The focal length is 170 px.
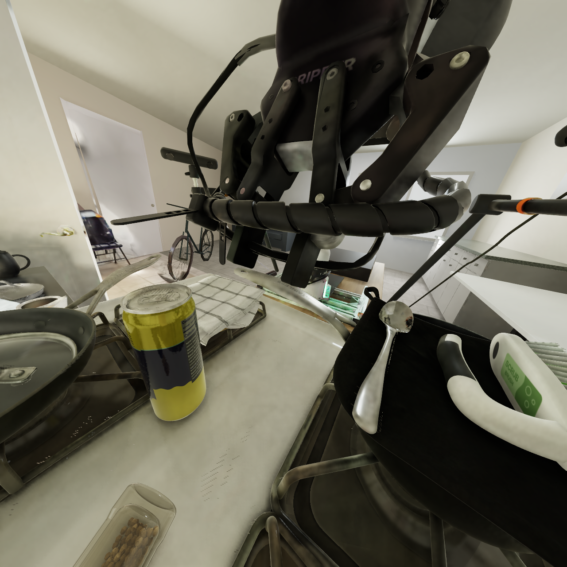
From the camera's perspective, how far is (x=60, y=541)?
12.3 cm

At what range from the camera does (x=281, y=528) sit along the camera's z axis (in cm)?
13.2

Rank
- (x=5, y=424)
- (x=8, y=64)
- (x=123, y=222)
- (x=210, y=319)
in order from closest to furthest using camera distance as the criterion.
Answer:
1. (x=123, y=222)
2. (x=5, y=424)
3. (x=210, y=319)
4. (x=8, y=64)

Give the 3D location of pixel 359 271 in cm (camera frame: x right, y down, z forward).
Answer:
(49.9, -7.8, 113.6)

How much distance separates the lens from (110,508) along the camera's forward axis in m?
0.14

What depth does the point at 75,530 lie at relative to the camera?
5.03 inches

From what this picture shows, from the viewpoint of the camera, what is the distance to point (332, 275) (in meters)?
1.09

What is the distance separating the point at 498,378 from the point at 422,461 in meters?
0.12

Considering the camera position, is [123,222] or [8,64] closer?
[123,222]

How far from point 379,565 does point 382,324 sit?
0.623 ft

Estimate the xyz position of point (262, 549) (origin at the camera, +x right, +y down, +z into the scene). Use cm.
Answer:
(-1.5, 19.9, 12.8)

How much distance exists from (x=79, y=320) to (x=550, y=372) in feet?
1.46

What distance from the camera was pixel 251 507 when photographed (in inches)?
5.71

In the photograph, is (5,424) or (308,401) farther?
(308,401)

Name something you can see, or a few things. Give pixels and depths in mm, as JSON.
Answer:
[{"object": "grate", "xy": [6, 481], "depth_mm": 133}, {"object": "brush", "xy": [529, 370], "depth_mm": 108}, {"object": "dark grey pan", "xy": [73, 319], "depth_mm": 227}, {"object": "silver spoon", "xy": [369, 405], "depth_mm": 95}]

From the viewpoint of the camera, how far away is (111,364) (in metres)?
0.27

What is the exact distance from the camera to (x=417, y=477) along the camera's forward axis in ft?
0.37

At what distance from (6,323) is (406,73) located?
0.45m
